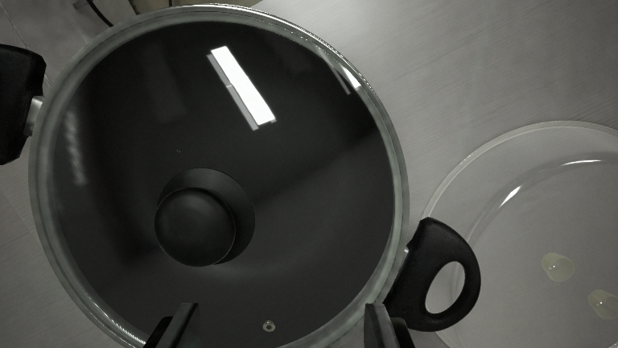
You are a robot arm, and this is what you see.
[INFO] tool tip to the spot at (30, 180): 8 inches
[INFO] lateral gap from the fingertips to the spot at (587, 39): 10 inches right
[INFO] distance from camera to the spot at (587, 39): 14 inches
